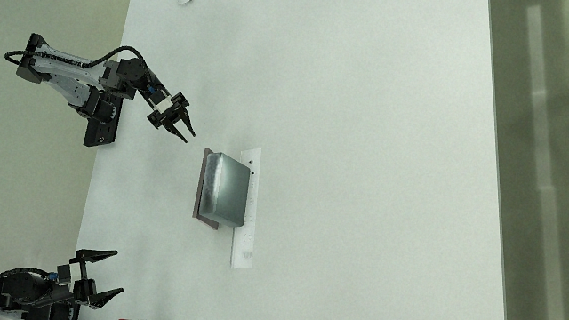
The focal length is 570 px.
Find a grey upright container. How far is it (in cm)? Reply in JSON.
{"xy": [229, 211], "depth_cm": 137.0}
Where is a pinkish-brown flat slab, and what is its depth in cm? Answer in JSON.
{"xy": [213, 224], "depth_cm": 143.4}
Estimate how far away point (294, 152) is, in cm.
141.5
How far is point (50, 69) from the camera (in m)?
1.397
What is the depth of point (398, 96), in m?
1.317
